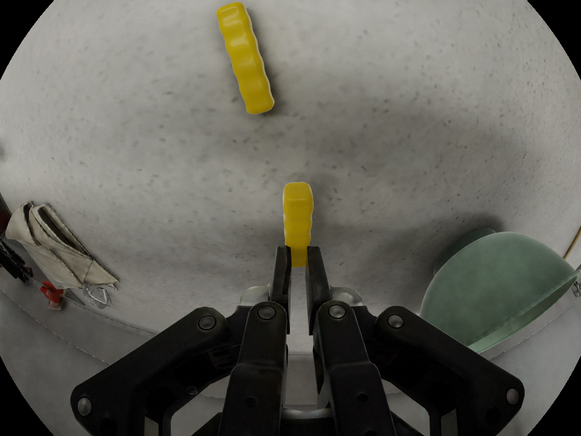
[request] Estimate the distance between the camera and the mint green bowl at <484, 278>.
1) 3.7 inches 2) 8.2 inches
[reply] 1)
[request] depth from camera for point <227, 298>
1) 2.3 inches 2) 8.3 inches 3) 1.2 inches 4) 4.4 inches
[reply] 2)
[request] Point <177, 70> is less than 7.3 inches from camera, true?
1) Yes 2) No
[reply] 1)
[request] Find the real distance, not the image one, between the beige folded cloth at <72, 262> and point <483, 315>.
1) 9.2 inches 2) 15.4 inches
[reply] 2)
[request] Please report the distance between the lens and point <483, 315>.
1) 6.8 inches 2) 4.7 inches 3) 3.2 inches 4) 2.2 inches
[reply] 3)
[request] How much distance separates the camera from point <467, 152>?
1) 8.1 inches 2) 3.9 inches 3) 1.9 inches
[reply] 2)
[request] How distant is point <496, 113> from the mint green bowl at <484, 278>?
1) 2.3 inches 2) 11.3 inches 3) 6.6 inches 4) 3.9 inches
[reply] 4)
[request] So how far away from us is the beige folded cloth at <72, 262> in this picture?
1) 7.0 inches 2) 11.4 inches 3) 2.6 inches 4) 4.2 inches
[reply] 1)
